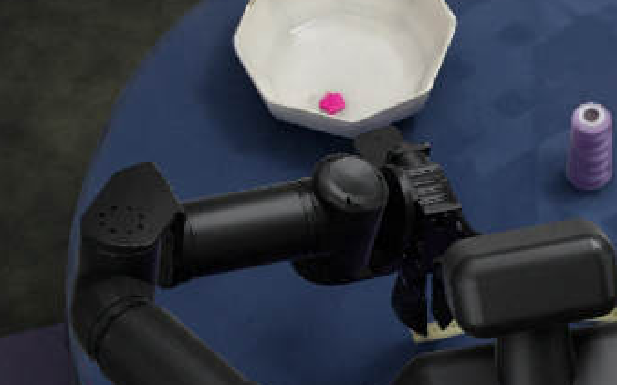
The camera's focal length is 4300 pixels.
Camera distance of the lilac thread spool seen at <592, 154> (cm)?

approx. 451 cm

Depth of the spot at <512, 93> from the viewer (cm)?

approx. 464 cm

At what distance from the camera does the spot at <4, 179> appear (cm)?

approx. 553 cm

